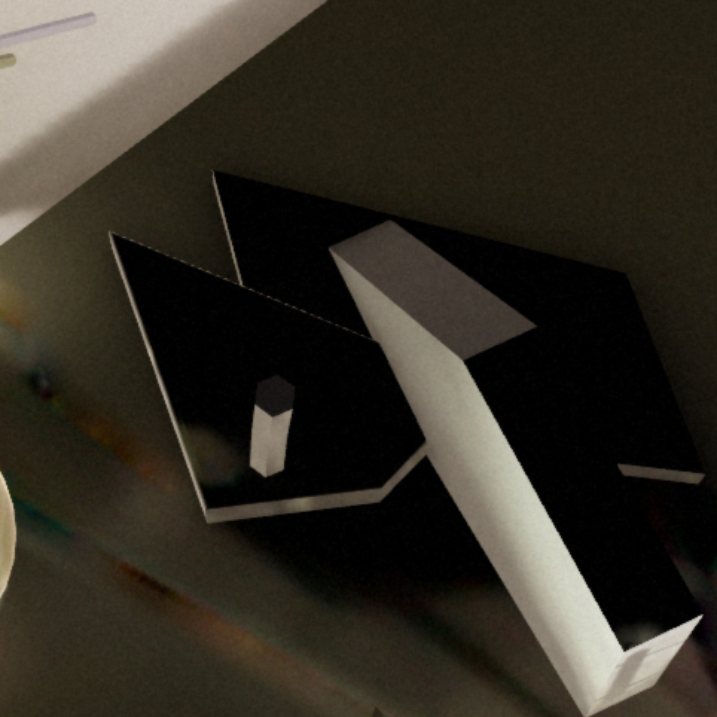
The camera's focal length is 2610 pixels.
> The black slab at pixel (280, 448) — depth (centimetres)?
103.6
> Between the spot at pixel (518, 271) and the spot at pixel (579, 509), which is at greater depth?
spot at pixel (518, 271)
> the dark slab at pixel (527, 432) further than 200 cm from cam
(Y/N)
N.
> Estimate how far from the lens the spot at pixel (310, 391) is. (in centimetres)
111.5
